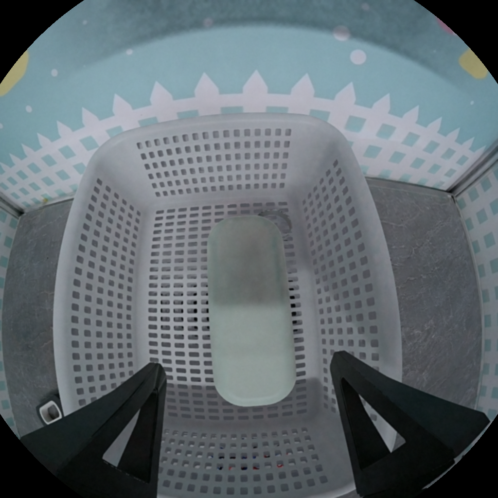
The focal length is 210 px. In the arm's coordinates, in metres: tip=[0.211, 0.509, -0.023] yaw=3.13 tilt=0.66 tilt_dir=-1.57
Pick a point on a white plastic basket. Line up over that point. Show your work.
White plastic basket: pixel (116, 153)
Going straight down, the gripper lands at: (247, 350)
Error right in the image ≈ -0.131 m
Error up in the image ≈ 0.194 m
Image right, in the arm's axes = (cos(yaw), sin(yaw)) = (cos(3.13), sin(3.13)) = (-1.000, 0.012)
Image up, in the arm's axes = (-sin(yaw), cos(yaw)) = (-0.012, -1.000)
Move = error right × image right + error up × image up = -0.131 × (-1.000, 0.012) + 0.194 × (-0.012, -1.000) = (0.129, -0.196) m
New position = tip + move = (0.211, 0.509) + (0.129, -0.196) = (0.340, 0.313) m
Distance to move = √(0.129² + (-0.196)²) = 0.235 m
Already lined up (within 0.02 m)? 0.235 ≥ 0.02, so no
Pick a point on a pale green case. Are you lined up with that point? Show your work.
Pale green case: pixel (250, 241)
Going straight down, the gripper lands at: (247, 350)
Error right in the image ≈ 0.009 m
Error up in the image ≈ 0.096 m
Image right, in the arm's axes = (cos(yaw), sin(yaw)) = (cos(3.13), sin(3.13)) = (-1.000, 0.012)
Image up, in the arm's axes = (-sin(yaw), cos(yaw)) = (-0.012, -1.000)
Move = error right × image right + error up × image up = 0.009 × (-1.000, 0.012) + 0.096 × (-0.012, -1.000) = (-0.010, -0.096) m
New position = tip + move = (0.211, 0.509) + (-0.010, -0.096) = (0.201, 0.413) m
Distance to move = √((-0.010)² + (-0.096)²) = 0.097 m
Lined up (within 0.02 m)? 0.097 ≥ 0.02, so no
